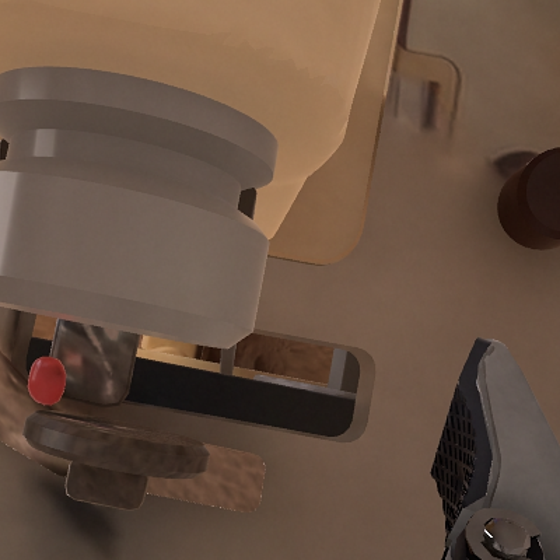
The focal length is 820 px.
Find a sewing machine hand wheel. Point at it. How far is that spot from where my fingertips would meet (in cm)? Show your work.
Where the fingertips would meet: at (156, 325), depth ≈ 14.9 cm
Sewing machine hand wheel: at (139, 234), depth ≈ 16.0 cm
Forward = object depth - fingertip depth = 16.0 - 14.9 = 1.1 cm
Right of the fingertips ≈ -0.4 cm
Down from the fingertips ≈ -1.7 cm
Distance = √(forward² + right² + down²) = √(1.1² + (-0.4)² + (-1.7)²) = 2.1 cm
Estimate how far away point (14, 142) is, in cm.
18.3
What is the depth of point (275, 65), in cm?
15.8
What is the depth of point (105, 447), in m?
0.28
